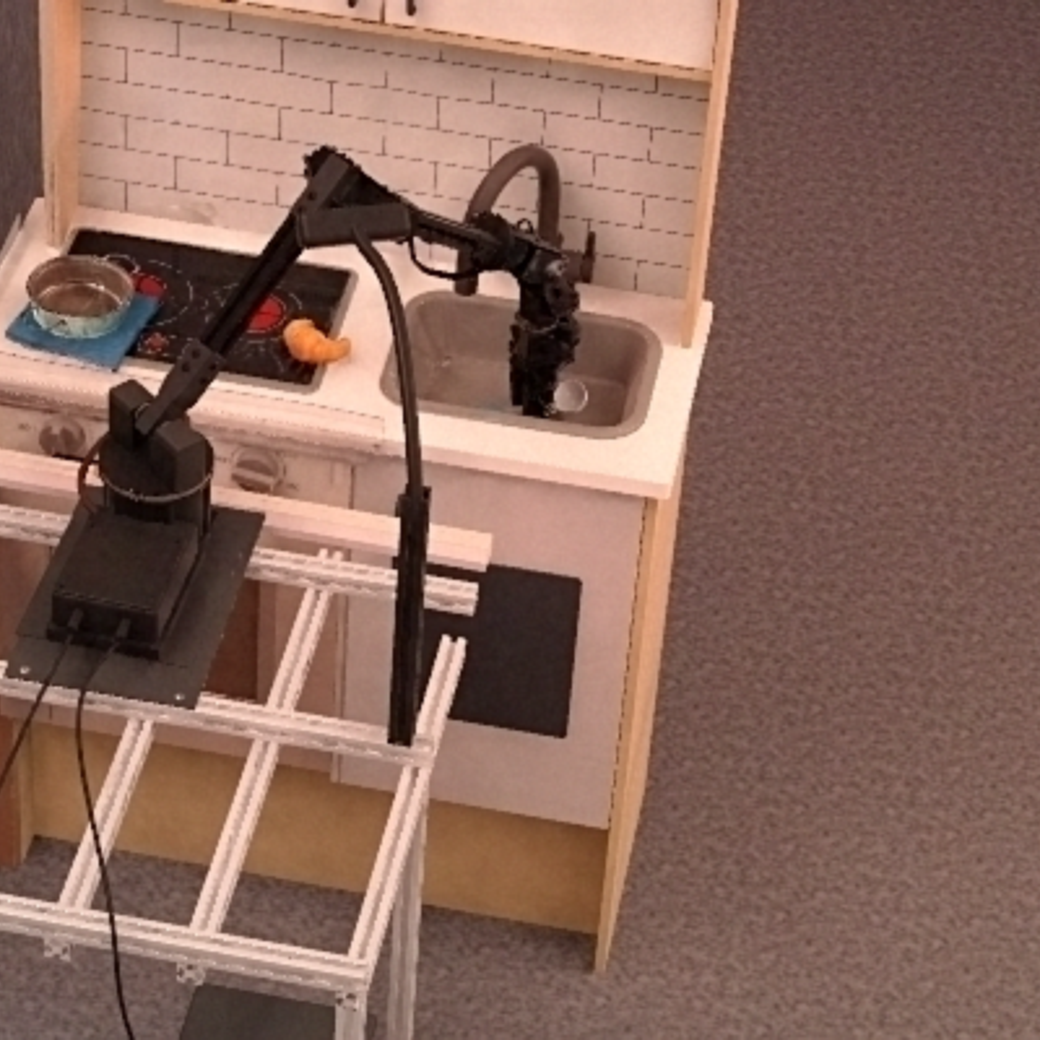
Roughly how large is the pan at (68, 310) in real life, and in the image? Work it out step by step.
Real size ≈ 9.5 cm
Opposite edges: (29, 296), (132, 296)
Apparent size = 132 - 29 = 103 px
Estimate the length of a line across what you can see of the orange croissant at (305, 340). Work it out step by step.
Real size ≈ 6.2 cm
Opposite edges: (283, 330), (342, 357)
Apparent size = √((342 - 283)² + (357 - 330)²) = 65 px
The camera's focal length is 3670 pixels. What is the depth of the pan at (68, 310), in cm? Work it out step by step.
Depth = focal length × real size / apparent size = 3670 × 9.5 / 103 = 338.5 cm
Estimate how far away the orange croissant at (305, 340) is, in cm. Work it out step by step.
Depth = focal length × real size / apparent size = 3670 × 6.2 / 65 = 350.1 cm
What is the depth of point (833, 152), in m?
4.810
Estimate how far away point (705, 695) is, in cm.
398.6
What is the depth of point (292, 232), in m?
3.043
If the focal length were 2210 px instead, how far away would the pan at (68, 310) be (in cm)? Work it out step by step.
Depth = focal length × real size / apparent size = 2210 × 9.5 / 103 = 203.8 cm
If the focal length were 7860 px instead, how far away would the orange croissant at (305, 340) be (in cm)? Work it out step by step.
Depth = focal length × real size / apparent size = 7860 × 6.2 / 65 = 749.7 cm
